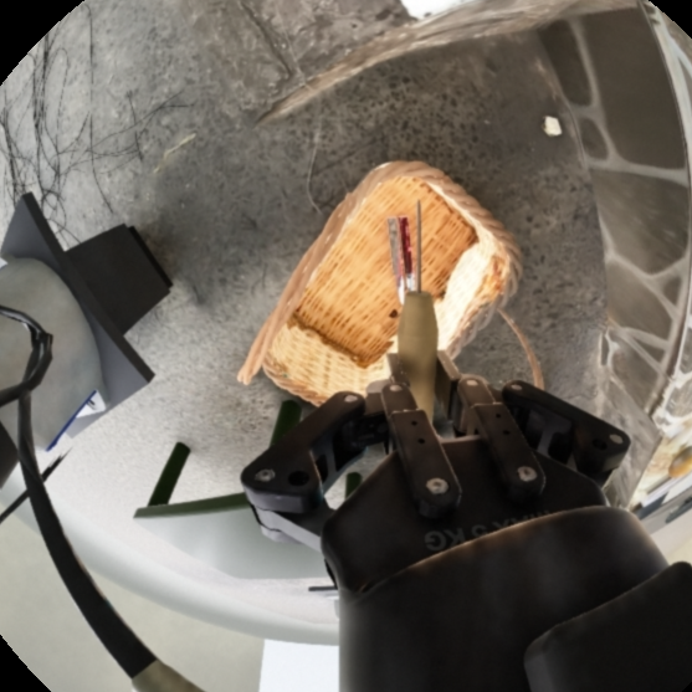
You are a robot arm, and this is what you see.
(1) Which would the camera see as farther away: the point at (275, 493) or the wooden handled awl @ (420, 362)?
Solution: The wooden handled awl @ (420, 362)
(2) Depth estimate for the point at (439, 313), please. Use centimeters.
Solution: About 31.9 centimeters
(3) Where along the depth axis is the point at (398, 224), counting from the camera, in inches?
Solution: About 12.3 inches
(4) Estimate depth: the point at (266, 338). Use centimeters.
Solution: About 14.0 centimeters
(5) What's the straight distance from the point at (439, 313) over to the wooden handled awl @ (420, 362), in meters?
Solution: About 0.185 meters
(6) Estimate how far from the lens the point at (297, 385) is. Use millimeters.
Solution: About 297 millimeters
